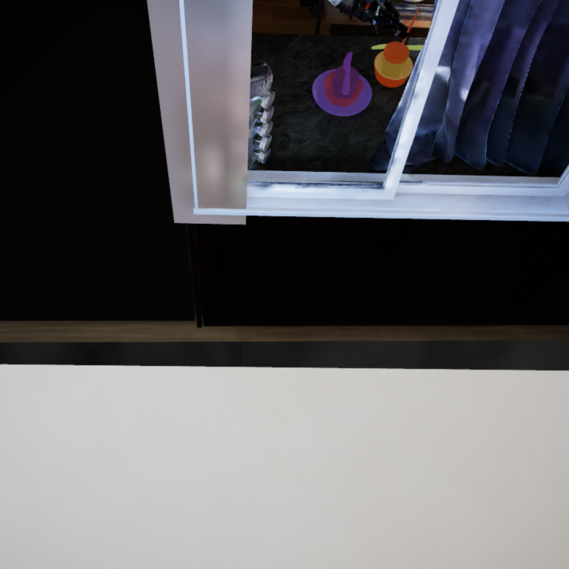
how far is the orange cup at 393,58 from the spot at pixel 484,69 in real life
Options: 0.30 metres | 1.77 metres | 0.98 metres | 0.55 metres
0.55 metres

Is the spot at pixel 409,81 or the orange cup at 393,58 the nearer one?
Options: the spot at pixel 409,81 | the orange cup at 393,58
the spot at pixel 409,81

Tell me the distance between the spot at pixel 409,81 and the spot at pixel 498,86.
Options: 0.45 metres | 0.22 metres
0.22 metres

depth of the spot at pixel 430,136
Options: 3.65 metres | 6.07 metres | 2.19 metres
2.19 metres

I'd like the distance from the camera to the spot at pixel 498,86.
Options: 1.82 metres | 1.09 metres | 0.66 metres | 3.03 metres
1.82 metres

Estimate the distance from the camera to the spot at pixel 471,94.
Options: 1.90 metres | 3.62 metres | 6.90 metres
1.90 metres

How far is the spot at pixel 431,92 from where the picture was taken?
Options: 8.26 metres | 1.93 metres | 3.14 metres | 5.09 metres
1.93 metres

how far apart the spot at pixel 471,94 and the spot at pixel 431,92
Options: 0.10 metres | 0.05 metres
0.10 metres

